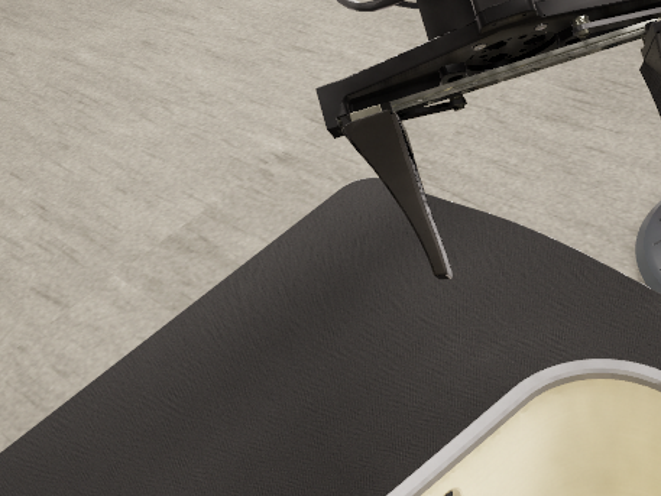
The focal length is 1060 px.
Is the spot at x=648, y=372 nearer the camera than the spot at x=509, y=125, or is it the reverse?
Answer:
the spot at x=648, y=372
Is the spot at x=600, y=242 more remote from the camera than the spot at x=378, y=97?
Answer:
yes
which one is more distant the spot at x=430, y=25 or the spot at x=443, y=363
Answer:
the spot at x=443, y=363
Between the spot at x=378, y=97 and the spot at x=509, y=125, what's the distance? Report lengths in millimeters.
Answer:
roughly 1814 millimeters
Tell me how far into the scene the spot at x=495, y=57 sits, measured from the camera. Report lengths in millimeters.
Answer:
roughly 455 millimeters
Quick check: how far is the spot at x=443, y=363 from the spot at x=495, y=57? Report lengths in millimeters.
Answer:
roughly 312 millimeters
